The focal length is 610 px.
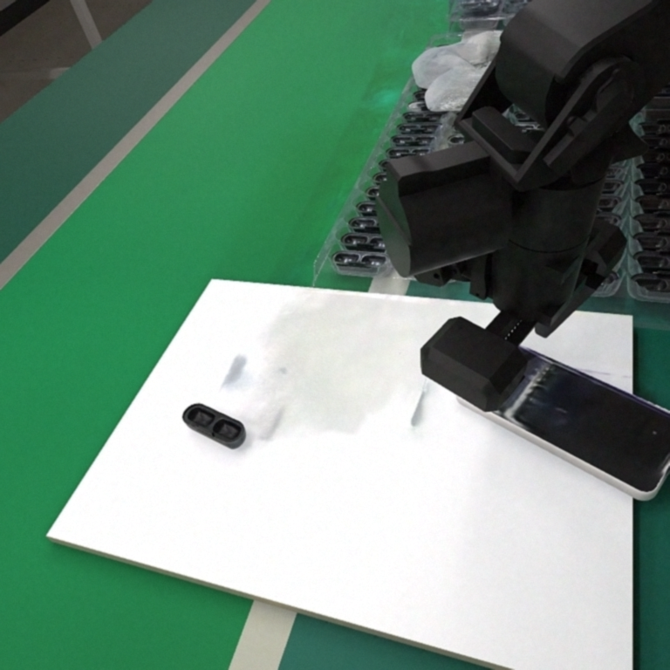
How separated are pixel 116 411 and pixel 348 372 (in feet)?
0.773

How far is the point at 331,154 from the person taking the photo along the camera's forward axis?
2.856ft

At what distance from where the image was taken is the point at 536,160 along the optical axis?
303mm

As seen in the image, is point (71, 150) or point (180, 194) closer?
point (180, 194)

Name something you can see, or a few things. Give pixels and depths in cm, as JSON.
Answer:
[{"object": "black housing", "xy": [227, 427], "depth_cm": 54.0}]

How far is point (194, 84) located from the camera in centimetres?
113.0

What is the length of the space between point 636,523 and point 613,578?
5.4 cm

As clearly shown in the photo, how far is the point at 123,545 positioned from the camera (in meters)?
0.491

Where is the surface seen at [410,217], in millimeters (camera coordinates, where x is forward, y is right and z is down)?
(326, 40, -62)

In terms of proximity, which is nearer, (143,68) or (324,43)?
(324,43)

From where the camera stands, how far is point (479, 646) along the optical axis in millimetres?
395

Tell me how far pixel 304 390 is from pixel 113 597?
0.228m

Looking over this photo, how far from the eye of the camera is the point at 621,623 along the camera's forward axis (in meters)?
0.389

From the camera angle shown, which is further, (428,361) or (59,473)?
(59,473)

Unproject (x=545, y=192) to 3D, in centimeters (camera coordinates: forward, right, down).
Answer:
(33.8, 11.6, -7.9)

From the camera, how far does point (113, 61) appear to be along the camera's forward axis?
128.9 centimetres

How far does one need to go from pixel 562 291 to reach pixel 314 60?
86.6 centimetres

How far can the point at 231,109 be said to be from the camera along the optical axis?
3.377 ft
